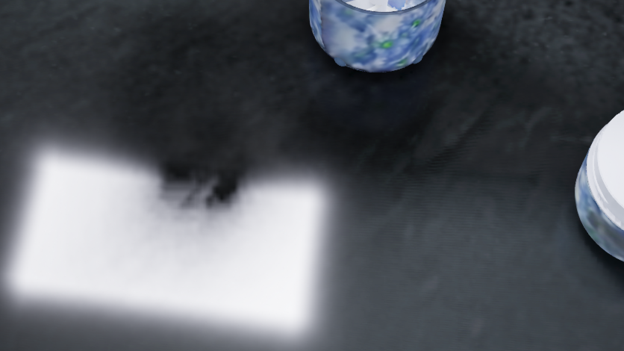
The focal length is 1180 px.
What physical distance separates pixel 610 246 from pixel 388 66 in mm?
179

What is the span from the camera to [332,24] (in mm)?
728

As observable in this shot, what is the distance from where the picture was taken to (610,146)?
2.198 feet

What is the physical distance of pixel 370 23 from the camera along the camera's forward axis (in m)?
0.708

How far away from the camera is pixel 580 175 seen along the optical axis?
69.8 centimetres

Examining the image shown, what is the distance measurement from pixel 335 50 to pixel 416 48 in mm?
51

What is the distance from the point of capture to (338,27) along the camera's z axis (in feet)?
2.382

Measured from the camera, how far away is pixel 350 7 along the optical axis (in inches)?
27.59

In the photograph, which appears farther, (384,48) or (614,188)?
(384,48)

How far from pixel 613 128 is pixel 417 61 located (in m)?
0.142

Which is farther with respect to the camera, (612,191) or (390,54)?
(390,54)

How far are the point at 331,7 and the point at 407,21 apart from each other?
0.047 m

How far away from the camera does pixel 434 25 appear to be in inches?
29.15

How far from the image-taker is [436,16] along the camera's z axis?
28.79 inches

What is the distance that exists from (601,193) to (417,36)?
0.499ft

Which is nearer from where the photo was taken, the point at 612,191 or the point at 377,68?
the point at 612,191

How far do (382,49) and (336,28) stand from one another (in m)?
0.032

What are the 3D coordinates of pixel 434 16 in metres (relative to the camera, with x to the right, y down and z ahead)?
(0.075, -0.098, 0.728)

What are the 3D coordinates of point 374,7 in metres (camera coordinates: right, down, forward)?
(0.040, -0.107, 0.756)

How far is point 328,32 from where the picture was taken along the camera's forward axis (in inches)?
29.17

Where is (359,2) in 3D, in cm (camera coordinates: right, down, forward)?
(3.0, -11.1, 75.7)
